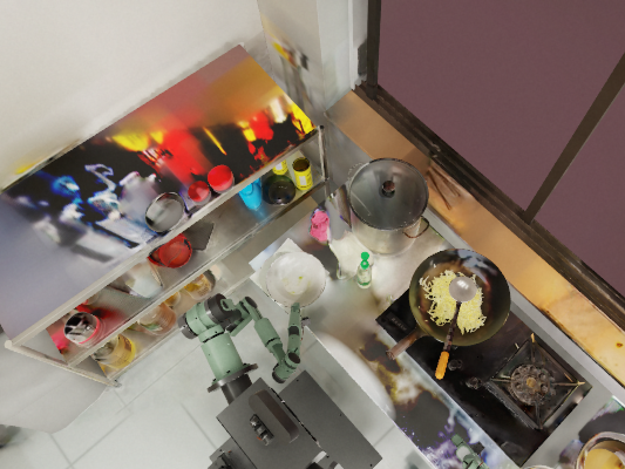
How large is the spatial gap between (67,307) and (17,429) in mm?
1333

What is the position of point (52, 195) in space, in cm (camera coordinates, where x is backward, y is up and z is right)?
(-241.1, 16.0, -105.4)

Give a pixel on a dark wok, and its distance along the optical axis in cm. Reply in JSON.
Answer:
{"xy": [468, 260], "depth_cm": 222.1}

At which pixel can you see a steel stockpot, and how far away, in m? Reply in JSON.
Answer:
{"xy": [403, 239], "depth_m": 2.350}

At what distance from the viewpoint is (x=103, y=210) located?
2367 millimetres

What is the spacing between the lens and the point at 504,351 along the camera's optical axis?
7.261 feet

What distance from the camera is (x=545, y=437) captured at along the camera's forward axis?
2.083m

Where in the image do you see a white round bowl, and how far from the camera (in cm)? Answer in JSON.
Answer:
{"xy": [298, 272], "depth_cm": 242.6}

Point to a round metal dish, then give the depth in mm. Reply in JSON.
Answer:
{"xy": [161, 212], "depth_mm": 2341}

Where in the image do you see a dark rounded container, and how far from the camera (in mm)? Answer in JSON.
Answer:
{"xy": [278, 192], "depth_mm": 2835}

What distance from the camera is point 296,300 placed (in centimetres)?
236.2

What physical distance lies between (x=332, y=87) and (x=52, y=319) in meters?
1.558

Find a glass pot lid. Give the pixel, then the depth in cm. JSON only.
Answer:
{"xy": [371, 196], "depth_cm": 223.2}

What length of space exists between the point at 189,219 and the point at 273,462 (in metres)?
1.055

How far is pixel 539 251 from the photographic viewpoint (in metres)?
2.460

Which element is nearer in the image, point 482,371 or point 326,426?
point 482,371

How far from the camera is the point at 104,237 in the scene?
2.320 meters

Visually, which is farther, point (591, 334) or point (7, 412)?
point (7, 412)

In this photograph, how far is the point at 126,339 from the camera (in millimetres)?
2959

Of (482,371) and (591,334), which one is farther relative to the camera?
(591,334)

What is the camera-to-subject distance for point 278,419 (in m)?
1.480

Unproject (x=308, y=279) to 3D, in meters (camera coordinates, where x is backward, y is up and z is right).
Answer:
(-2.409, -0.186, -0.014)

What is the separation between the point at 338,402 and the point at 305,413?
41.1 centimetres
